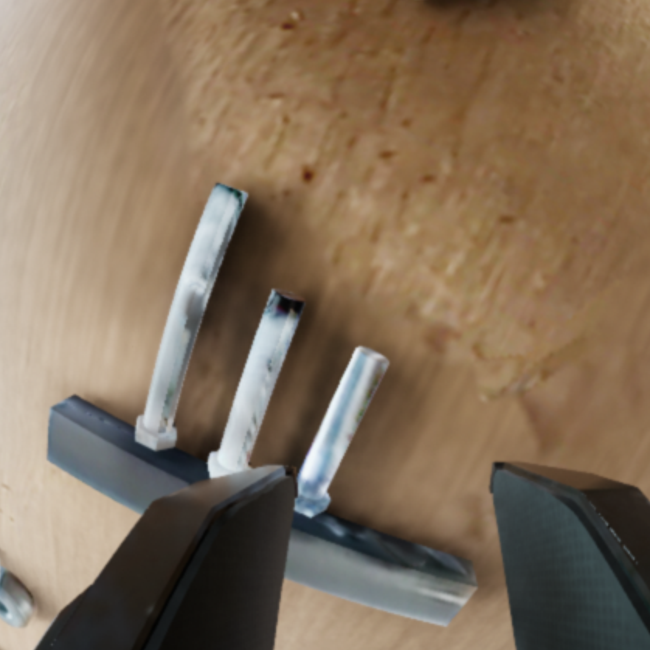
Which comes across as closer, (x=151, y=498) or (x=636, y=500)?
(x=636, y=500)

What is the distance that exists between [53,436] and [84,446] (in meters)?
0.01

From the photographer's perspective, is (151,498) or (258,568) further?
(151,498)

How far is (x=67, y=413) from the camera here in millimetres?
97

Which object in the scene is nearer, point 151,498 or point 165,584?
point 165,584

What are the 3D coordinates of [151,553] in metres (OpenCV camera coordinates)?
(-0.015, 0.018, 0.030)

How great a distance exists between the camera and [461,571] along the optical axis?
0.09 m

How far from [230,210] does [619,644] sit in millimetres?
90

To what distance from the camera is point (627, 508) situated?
2.9cm

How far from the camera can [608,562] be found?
0.078ft

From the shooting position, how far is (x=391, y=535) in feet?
0.33

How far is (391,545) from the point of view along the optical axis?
0.313ft

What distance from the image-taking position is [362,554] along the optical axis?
89 mm

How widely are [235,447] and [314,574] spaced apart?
0.04 m

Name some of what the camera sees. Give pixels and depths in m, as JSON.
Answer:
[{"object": "grey metal bar", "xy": [449, 579], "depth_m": 0.088}]

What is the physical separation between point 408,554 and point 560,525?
0.232 ft

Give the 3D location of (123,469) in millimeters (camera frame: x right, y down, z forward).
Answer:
(-51, 34, 95)

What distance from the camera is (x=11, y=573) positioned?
132mm
